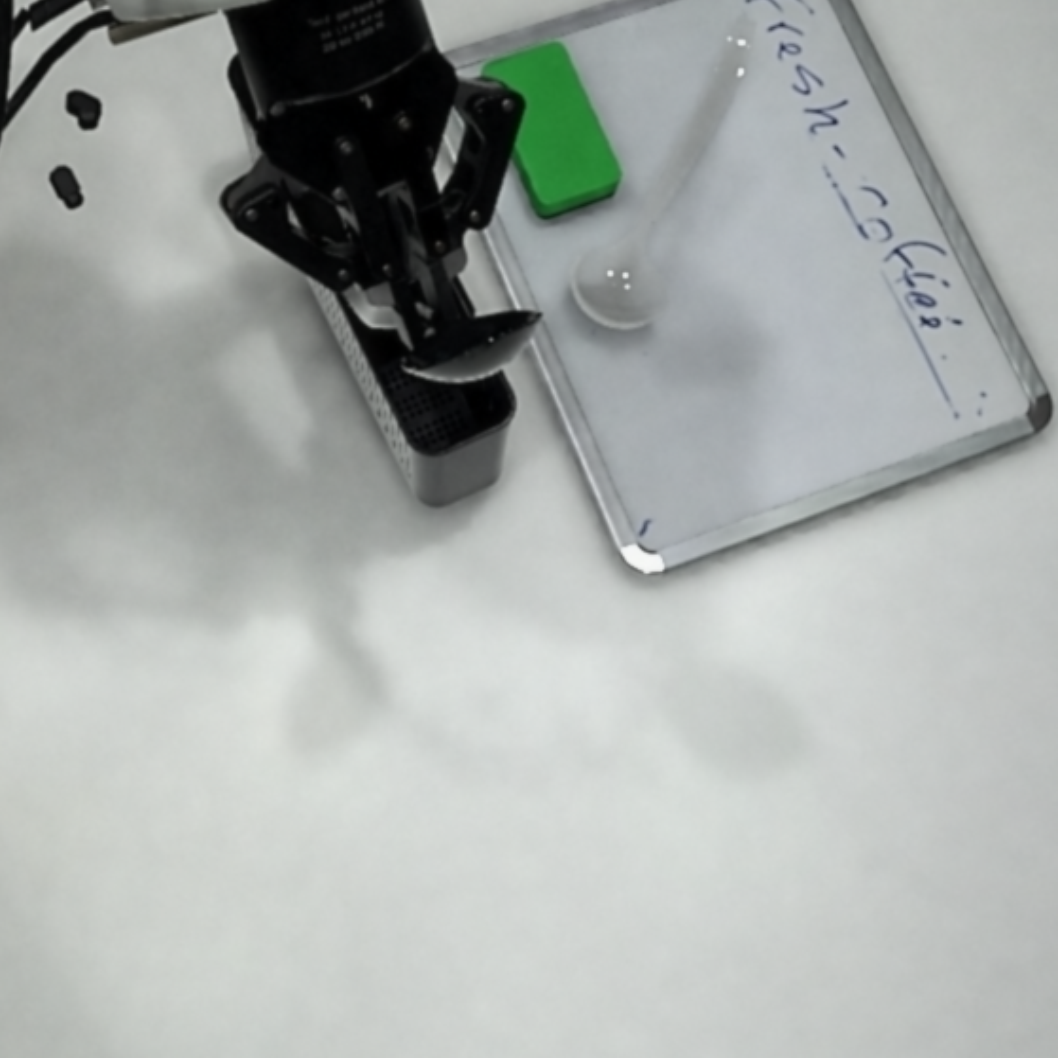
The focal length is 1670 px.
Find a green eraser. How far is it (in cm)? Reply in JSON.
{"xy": [578, 154], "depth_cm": 100.9}
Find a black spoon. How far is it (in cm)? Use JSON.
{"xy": [504, 337], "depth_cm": 62.8}
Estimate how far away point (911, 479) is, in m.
0.985
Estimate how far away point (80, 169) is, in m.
1.031
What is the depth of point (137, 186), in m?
1.030
